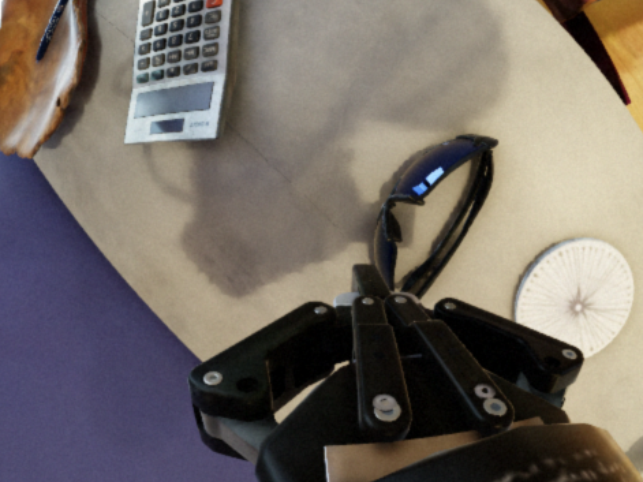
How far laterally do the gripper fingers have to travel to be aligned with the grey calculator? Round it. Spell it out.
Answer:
left five inches
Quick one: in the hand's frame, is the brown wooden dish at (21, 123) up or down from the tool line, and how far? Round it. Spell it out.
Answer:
up five inches
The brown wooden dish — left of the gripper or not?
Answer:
yes
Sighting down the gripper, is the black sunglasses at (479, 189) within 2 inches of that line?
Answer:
no
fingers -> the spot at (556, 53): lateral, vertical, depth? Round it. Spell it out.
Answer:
right five inches / up six inches / forward one inch
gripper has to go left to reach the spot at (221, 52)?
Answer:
yes
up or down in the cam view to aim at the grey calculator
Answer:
up
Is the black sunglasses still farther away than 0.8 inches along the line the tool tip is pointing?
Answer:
yes
